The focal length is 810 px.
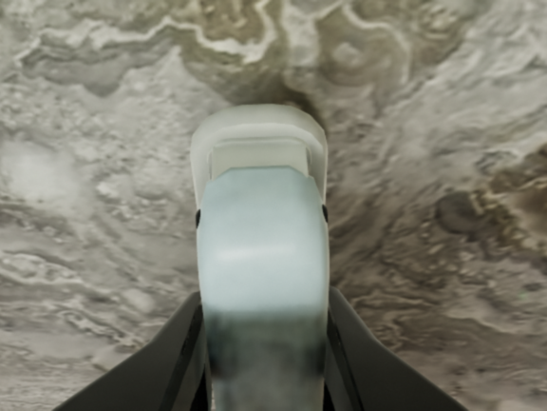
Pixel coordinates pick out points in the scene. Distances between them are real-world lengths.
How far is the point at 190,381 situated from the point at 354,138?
0.206 feet

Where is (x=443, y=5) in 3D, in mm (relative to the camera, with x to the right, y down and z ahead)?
(30, -35, 143)

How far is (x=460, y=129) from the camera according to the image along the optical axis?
6.52 inches

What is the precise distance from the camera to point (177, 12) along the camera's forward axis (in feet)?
0.468

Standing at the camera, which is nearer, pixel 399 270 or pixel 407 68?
pixel 407 68

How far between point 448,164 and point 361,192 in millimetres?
20

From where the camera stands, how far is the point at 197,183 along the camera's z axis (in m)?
0.139

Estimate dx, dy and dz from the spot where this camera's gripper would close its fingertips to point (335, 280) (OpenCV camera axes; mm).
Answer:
(17, -5, 31)

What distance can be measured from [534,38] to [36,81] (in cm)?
9.3

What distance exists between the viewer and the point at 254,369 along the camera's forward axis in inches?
5.36

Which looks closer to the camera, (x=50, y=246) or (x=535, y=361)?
(x=50, y=246)

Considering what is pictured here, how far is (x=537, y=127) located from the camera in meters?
0.166

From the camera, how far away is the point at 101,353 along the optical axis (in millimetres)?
227

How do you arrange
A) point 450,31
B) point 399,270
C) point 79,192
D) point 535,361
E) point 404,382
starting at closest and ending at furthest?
point 404,382
point 450,31
point 79,192
point 399,270
point 535,361

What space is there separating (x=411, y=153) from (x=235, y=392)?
6.3 centimetres

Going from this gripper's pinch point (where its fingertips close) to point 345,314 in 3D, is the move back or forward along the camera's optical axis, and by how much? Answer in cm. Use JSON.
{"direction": "back", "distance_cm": 2.4}

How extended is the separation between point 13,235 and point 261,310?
8.5cm

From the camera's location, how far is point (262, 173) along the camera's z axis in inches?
4.91

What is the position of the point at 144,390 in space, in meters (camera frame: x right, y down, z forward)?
(-0.018, 0.026, 0.117)

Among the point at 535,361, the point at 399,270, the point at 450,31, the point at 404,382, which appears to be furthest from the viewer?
the point at 535,361

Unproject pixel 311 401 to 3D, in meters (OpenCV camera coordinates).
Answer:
(0.007, 0.035, 0.145)

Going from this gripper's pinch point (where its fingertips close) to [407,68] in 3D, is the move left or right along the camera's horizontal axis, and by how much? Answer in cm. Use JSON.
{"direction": "right", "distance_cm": 2.7}

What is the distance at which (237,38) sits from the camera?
0.147 meters

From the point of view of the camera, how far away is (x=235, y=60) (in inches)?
5.94

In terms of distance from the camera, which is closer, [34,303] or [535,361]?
[34,303]

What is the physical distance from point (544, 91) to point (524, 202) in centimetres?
3.3

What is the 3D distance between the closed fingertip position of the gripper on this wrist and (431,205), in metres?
0.046
